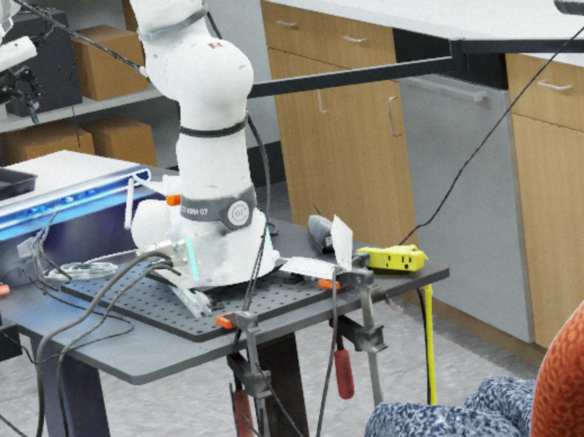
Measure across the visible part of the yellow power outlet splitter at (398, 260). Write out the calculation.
Real span ~ 8.8 cm
Endpoints: (369, 262), (423, 259)
Span in pixels = sqrt((423 - 369)**2 + (262 - 259)**2) = 54 px
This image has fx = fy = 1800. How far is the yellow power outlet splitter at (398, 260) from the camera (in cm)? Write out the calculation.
Depth = focal length * real span / span in pixels = 1800 * 8.8 / 54 = 293.3 cm
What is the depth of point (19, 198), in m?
3.206
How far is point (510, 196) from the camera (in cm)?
422.3
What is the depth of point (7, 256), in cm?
310.9
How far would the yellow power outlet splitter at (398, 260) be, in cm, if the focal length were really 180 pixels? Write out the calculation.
Depth = focal length * real span / span in pixels = 180 * 8.8 / 54 = 29.3 cm
